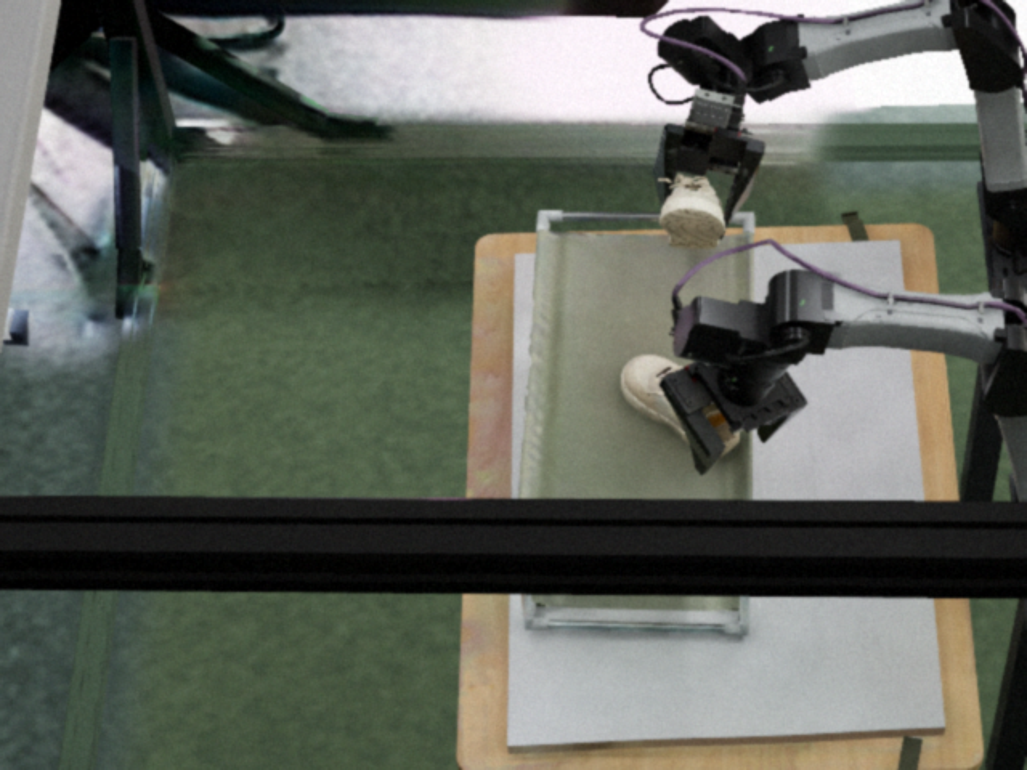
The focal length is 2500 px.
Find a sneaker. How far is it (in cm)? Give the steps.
Position in the image: (690, 228)
Endpoints: (661, 210), (721, 210)
Apparent size = 721 − 661 = 60 px
Physical size ≈ 6.9 cm
Depth = focal length × physical size / apparent size = 2500 × 6.9 / 60 = 287.5 cm
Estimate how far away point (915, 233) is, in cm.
330.0
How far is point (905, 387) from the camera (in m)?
3.13
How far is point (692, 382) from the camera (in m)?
2.74
